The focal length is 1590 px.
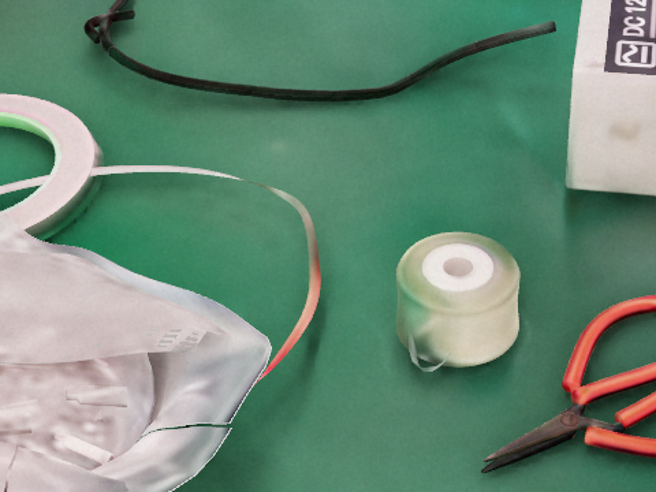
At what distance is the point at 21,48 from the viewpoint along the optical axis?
79.0cm

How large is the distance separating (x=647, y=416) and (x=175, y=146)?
0.26 metres

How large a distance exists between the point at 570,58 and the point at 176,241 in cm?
22.2

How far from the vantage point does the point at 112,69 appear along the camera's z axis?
30.40 inches

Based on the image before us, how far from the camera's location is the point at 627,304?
61.5 centimetres

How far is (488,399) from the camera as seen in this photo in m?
0.59

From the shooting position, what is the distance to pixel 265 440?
0.58 meters

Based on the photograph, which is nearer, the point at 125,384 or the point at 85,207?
the point at 125,384

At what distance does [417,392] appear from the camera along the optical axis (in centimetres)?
59.3

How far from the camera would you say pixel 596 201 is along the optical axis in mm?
677

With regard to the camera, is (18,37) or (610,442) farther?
(18,37)

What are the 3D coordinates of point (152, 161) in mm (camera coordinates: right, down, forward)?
(-79, -38, 712)

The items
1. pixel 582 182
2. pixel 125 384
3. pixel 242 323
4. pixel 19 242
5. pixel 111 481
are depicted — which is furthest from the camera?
pixel 582 182

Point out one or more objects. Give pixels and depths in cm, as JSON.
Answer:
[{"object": "tape roll", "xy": [88, 167], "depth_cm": 69.5}, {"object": "black cable", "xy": [409, 79], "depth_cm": 74.6}]

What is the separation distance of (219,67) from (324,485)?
10.83 inches

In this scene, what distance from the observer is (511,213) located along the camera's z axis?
0.67m

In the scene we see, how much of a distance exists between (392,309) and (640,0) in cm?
17.8

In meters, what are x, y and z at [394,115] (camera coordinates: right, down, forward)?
(0.031, -0.060, 0.732)
